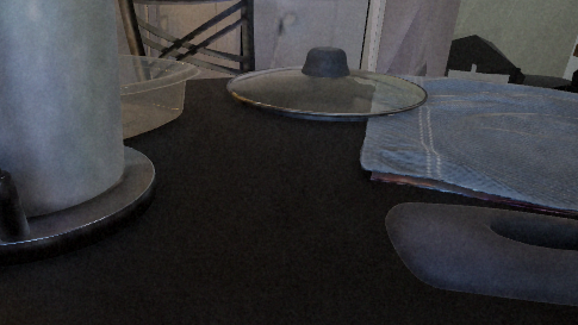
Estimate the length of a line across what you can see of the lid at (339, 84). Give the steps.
Real size ≈ 26.6 cm
Endpoints: (231, 78), (424, 89)
Apparent size = √((424 - 231)² + (89 - 78)²) = 193 px
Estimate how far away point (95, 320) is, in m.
0.21
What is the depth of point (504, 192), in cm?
32.6
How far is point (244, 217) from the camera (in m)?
0.30
